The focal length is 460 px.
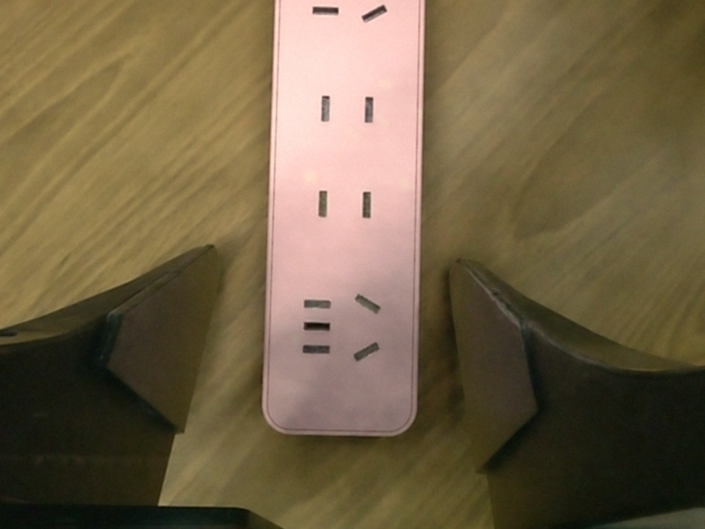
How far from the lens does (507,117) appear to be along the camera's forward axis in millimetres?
163

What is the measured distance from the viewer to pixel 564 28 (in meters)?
0.16

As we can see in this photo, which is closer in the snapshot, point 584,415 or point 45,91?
point 584,415

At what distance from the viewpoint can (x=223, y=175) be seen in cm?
16.3

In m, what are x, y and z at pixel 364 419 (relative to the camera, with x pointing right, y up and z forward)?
(0.003, -0.044, 0.132)

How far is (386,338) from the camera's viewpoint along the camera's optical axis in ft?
0.43

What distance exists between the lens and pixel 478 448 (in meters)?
0.12

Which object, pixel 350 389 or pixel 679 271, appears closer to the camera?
pixel 350 389

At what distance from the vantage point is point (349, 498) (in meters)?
0.16

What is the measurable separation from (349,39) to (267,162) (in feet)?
0.16

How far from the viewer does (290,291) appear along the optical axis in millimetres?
133

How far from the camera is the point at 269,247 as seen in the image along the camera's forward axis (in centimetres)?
13.4

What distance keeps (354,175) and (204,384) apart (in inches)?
3.48

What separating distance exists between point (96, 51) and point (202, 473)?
0.15 metres

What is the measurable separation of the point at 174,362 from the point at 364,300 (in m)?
0.05

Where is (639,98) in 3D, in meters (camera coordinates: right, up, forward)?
(0.102, 0.059, 0.162)

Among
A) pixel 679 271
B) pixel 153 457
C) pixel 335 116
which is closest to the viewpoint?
pixel 153 457

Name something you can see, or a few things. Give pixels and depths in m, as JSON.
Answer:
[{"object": "pink power strip", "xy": [364, 23], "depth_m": 0.136}]
